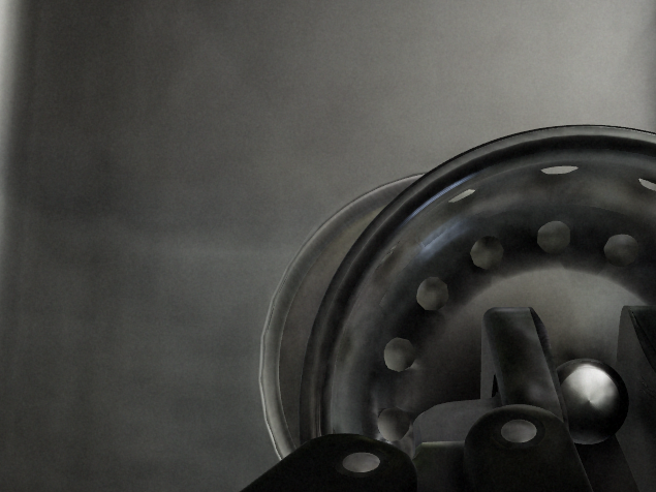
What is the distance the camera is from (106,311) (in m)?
0.335

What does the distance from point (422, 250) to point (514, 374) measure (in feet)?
0.128

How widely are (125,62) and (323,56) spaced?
6.0 centimetres

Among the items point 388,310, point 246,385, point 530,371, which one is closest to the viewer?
point 530,371

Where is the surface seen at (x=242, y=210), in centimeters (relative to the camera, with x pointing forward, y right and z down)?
(33.7, -2.6, -1.1)

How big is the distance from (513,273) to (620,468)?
1.43 inches

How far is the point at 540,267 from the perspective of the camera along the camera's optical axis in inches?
7.17

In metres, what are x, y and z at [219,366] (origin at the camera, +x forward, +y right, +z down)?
(0.334, -0.032, 0.036)

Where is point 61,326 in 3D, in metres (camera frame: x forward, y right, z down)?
(0.335, -0.080, 0.024)

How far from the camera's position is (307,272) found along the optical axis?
337mm

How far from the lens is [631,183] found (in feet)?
0.564

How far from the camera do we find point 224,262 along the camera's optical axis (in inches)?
13.23

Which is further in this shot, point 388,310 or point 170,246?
point 170,246

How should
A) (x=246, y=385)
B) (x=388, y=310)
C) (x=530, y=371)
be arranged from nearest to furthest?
1. (x=530, y=371)
2. (x=388, y=310)
3. (x=246, y=385)

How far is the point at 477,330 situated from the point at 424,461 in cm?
5.6

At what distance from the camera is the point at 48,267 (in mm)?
336

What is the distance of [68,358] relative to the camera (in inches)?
13.17

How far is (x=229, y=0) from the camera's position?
34.1cm

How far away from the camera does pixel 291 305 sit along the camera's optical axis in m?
0.336

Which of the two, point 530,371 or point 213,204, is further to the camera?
point 213,204

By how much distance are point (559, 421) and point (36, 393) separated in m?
0.239

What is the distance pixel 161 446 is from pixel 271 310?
5.2 centimetres

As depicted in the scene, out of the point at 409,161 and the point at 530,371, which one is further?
the point at 409,161
